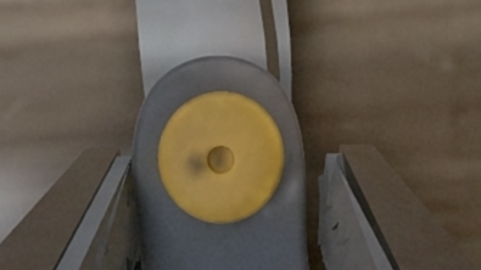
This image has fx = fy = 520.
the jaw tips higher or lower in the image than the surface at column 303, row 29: lower
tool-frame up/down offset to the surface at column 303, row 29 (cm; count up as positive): 2.0
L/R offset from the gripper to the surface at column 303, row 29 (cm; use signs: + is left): -1.1
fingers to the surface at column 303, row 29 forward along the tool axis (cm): 1.8
